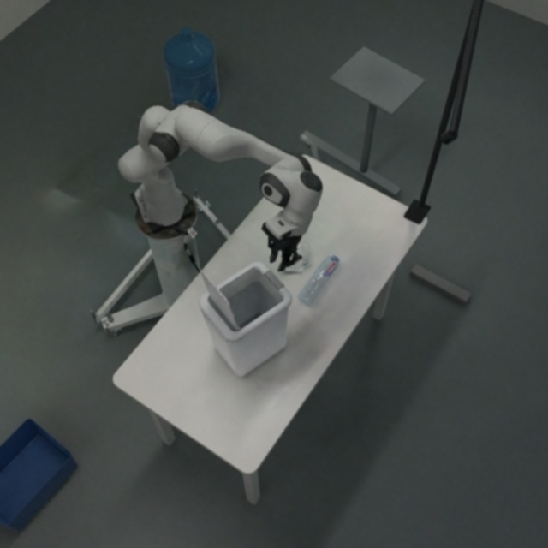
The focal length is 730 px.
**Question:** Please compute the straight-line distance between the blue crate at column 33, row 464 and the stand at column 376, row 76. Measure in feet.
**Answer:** Around 7.3 feet.

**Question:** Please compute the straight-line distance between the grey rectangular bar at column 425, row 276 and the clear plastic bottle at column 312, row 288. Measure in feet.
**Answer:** Around 3.5 feet.

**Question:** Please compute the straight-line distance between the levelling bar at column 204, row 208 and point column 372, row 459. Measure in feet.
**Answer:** Around 4.8 feet.

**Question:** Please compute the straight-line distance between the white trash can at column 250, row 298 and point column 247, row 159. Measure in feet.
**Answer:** Around 5.3 feet.

